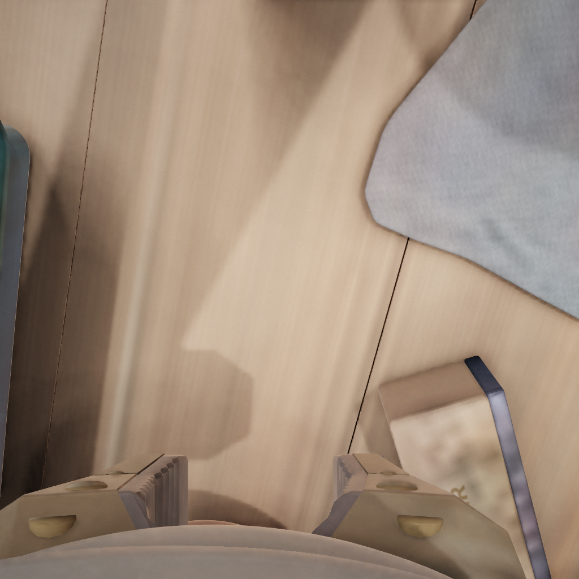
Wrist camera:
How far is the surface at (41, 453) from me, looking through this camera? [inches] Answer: About 12.8 inches.
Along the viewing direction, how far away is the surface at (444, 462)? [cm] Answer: It's roughly 28.1 centimetres from the lens.
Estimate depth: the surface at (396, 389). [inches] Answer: The surface at (396, 389) sits about 11.9 inches away.
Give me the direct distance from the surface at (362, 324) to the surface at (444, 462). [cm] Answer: It's about 7.1 centimetres.
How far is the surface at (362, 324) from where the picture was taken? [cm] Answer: The depth is 30.5 centimetres.
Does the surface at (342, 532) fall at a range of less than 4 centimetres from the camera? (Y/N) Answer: N.
